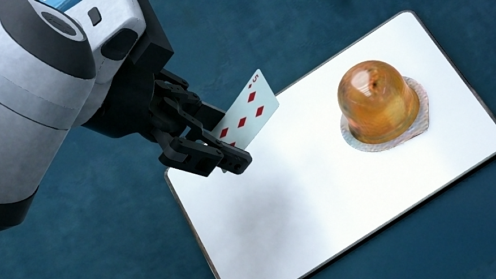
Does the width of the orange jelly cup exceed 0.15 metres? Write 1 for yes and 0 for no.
0
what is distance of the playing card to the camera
1.63 metres.
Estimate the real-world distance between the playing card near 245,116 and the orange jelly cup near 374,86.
0.12 metres.
